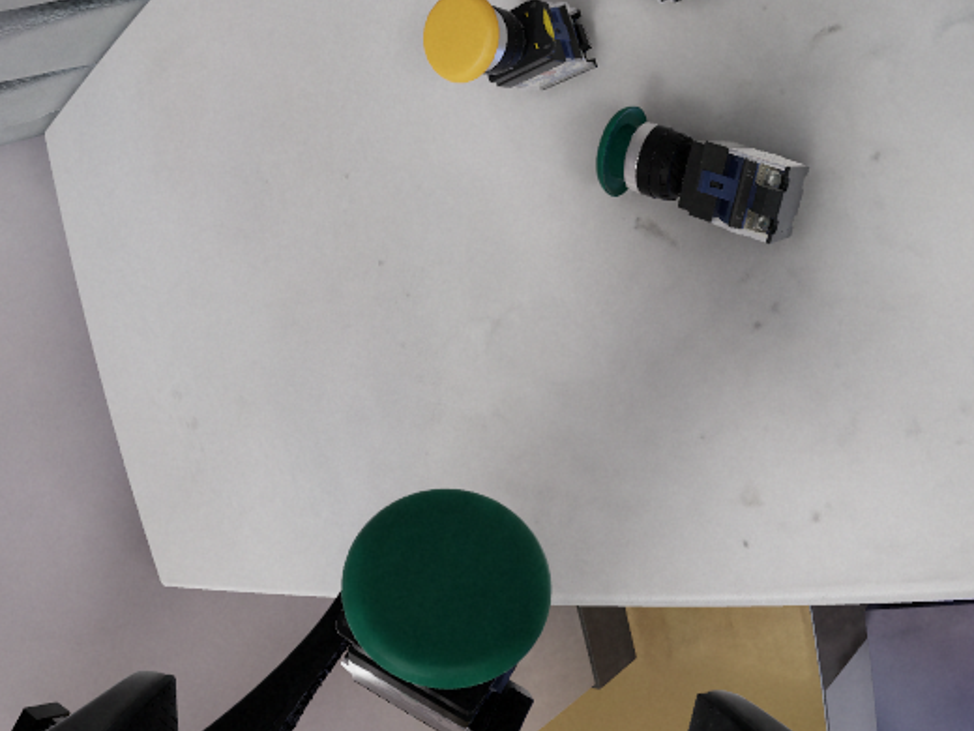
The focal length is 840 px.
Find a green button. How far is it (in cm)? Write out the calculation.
Pixel: (431, 608)
Endpoints: (350, 546), (528, 652)
Apparent span = sqrt((528 - 350)^2 + (652 - 546)^2) = 207 px
Real span ≈ 3.8 cm
Depth = focal length * real span / apparent span = 840 * 3.8 / 207 = 15.4 cm
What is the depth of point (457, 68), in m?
0.31
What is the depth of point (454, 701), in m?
0.17
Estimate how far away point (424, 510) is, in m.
0.15
